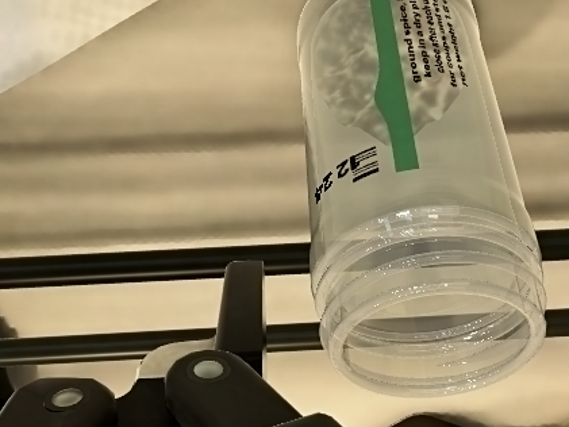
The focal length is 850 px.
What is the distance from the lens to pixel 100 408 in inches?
4.32

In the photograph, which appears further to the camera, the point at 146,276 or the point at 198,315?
the point at 198,315

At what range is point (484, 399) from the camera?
39.9 cm

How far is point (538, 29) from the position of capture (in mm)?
232

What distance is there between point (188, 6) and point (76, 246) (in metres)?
0.113

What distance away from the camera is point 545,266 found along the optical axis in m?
0.319

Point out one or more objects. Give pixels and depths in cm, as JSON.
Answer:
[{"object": "black wire rack", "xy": [43, 268], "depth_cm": 23.4}, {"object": "small clear jar", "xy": [398, 246], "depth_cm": 15.8}]

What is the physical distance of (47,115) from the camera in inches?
9.95

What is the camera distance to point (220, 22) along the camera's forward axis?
0.228 metres

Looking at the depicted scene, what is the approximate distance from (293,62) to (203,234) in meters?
0.083

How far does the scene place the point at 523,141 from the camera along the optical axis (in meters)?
0.266

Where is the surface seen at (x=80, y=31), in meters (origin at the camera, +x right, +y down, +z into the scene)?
(-0.048, -0.043, 0.203)

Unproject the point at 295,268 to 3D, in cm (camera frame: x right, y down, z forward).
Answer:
(0.3, 1.5, 23.4)

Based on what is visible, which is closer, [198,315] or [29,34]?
[29,34]

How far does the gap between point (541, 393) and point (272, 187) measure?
19.5cm

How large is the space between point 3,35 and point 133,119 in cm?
6.0

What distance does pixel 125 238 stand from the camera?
0.298 m
